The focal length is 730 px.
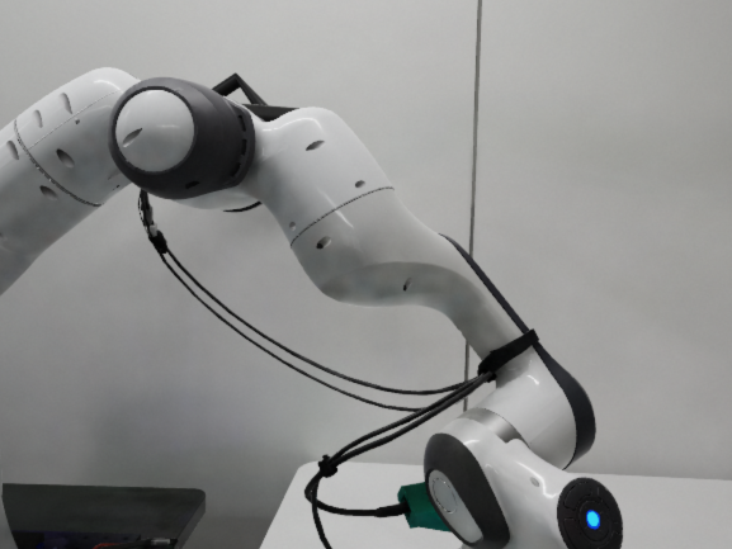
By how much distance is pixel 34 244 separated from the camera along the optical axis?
0.742m

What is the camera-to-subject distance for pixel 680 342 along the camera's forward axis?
51.65 inches

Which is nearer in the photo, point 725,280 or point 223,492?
point 725,280

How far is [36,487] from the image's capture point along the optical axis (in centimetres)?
111.5

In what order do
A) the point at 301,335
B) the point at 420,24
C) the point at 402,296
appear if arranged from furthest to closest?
the point at 301,335 → the point at 420,24 → the point at 402,296

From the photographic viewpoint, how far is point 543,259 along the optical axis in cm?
131.6

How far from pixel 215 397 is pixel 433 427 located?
1.399 feet

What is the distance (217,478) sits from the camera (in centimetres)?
148.8

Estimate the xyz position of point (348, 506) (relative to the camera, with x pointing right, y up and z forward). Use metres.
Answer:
(-0.028, -0.399, 1.273)

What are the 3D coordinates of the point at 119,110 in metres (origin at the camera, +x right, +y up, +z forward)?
(-0.202, 0.136, 0.625)

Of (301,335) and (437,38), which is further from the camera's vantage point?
(301,335)

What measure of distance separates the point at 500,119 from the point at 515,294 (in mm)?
320

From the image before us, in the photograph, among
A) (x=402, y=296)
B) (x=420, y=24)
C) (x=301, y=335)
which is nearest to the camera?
(x=402, y=296)

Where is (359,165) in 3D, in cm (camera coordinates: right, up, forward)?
(-0.5, 9.7, 65.1)

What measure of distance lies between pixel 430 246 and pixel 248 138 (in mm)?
186

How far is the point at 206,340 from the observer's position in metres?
1.433

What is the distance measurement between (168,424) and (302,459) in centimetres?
27.2

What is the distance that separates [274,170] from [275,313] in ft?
2.542

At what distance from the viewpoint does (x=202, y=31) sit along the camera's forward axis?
51.85 inches

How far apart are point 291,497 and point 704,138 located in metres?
0.963

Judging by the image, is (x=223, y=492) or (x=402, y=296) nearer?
(x=402, y=296)

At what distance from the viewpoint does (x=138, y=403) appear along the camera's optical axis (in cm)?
147.7

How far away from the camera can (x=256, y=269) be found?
139.1 cm
